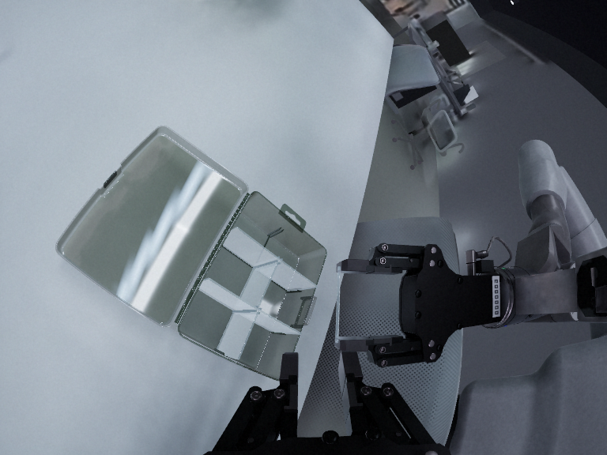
From the lens, the grey clear plastic box seen at (125, 239) is about 19.5cm away.
The range from the camera to the short clear divider seen at (238, 323) is 24.2cm.
Going straight from the grey clear plastic box seen at (125, 239) to point (361, 442) covers 22.2cm.
